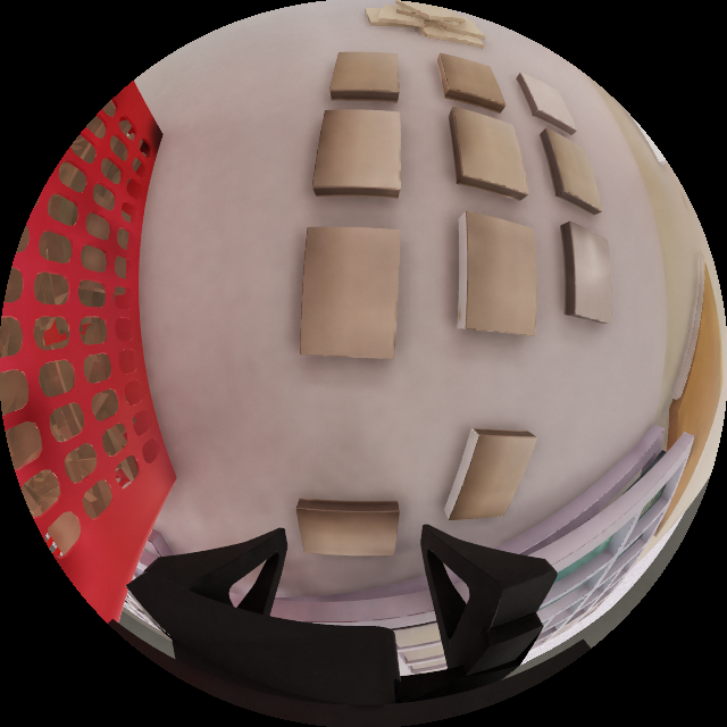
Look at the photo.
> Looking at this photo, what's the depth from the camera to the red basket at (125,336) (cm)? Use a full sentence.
The range from the camera to the red basket at (125,336) is 9.9 cm.
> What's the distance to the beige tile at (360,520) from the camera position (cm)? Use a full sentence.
The camera is separated from the beige tile at (360,520) by 11.0 cm.
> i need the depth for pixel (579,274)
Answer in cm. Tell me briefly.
Looking through the camera, pixel (579,274) is about 9.1 cm away.
